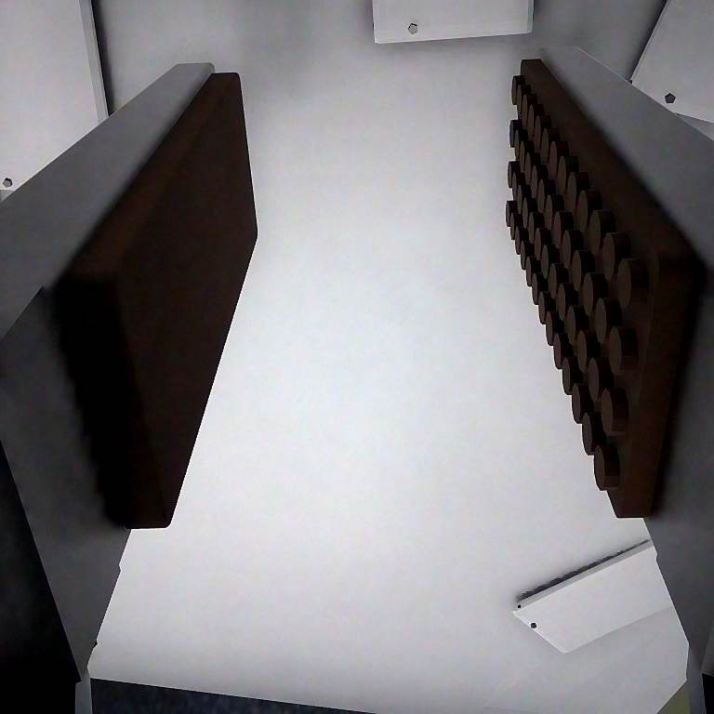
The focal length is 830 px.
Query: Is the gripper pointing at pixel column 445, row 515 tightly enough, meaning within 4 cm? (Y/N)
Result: N.
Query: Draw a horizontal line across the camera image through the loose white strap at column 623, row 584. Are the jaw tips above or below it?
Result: Above.
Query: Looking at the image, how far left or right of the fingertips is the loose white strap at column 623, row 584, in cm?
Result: Right by 5.8 cm.
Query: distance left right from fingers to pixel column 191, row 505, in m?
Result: Left by 0.040 m.
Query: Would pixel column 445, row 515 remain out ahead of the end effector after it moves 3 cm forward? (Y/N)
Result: Y.
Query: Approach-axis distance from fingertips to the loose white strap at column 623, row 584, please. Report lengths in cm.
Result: About 4.1 cm.
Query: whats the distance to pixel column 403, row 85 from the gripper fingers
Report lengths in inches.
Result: About 1.2 in.
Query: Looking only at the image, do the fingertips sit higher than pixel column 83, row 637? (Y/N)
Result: Y.
